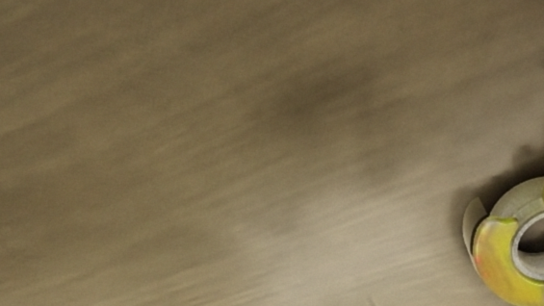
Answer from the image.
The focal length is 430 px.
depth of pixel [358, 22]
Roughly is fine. 13 cm.
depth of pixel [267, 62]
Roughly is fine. 14 cm.
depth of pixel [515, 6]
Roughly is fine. 12 cm.
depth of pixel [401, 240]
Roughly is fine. 15 cm.
